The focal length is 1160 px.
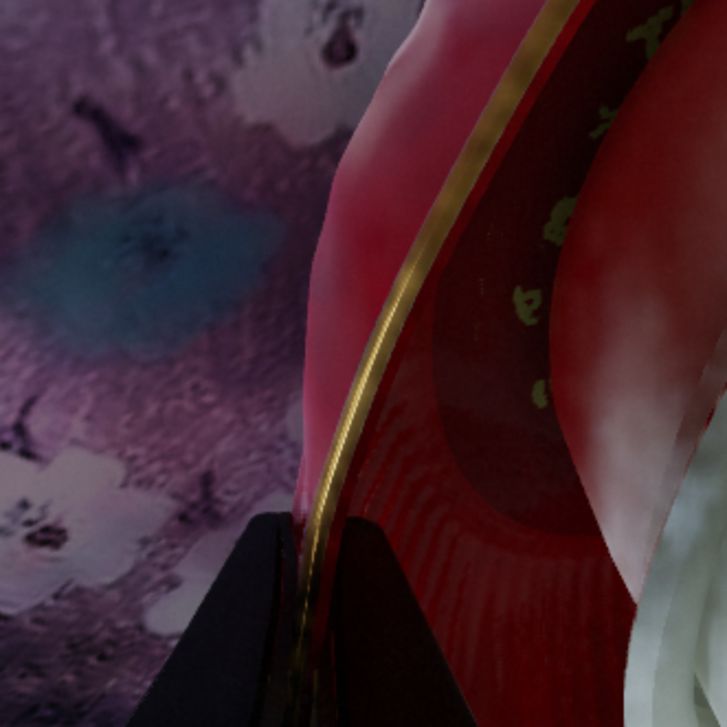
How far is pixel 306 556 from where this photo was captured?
0.066 metres

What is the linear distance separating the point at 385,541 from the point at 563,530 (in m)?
0.084

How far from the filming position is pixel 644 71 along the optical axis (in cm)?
12.3

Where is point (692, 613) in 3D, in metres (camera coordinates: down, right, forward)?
(0.021, 0.028, 0.101)

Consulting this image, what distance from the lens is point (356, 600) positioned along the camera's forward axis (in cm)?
8.3

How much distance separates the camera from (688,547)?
94mm

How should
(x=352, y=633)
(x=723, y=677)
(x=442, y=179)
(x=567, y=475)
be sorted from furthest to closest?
(x=567, y=475), (x=723, y=677), (x=352, y=633), (x=442, y=179)

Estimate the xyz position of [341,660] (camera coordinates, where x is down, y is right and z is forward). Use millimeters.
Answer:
(19, -1, 75)

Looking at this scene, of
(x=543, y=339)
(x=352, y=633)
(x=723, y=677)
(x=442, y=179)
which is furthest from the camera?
(x=543, y=339)

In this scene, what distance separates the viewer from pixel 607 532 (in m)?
0.129

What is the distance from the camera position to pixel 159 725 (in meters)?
0.066

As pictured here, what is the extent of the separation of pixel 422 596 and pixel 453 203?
0.338 feet

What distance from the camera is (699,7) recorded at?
11.8 centimetres

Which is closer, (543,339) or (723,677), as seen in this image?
(723,677)

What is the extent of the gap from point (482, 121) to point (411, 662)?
0.121 ft

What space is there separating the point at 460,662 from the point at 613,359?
2.36 inches

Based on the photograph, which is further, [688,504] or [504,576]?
[504,576]

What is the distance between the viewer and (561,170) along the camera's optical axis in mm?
129

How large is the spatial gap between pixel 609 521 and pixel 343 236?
67 millimetres

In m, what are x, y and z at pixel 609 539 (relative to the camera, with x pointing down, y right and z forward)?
(0.019, 0.027, 0.129)

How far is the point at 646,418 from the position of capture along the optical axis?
0.110 m

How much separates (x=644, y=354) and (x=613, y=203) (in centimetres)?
1.8

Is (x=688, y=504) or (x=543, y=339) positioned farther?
(x=543, y=339)
